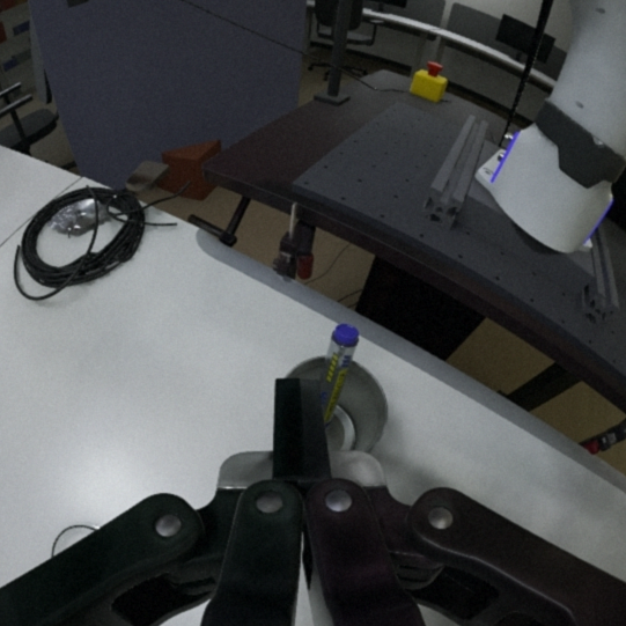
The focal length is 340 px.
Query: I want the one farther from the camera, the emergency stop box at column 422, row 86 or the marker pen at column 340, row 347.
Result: The emergency stop box sits farther back.
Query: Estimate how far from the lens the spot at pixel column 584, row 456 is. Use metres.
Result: The depth is 0.329 metres.
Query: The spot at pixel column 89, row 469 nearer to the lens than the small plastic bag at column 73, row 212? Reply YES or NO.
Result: YES
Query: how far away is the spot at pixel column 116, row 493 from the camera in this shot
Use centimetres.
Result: 25.5 centimetres from the camera.
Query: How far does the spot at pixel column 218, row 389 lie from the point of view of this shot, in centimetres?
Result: Close to 33.0 centimetres.
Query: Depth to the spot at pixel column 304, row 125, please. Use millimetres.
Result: 517 millimetres from the camera.
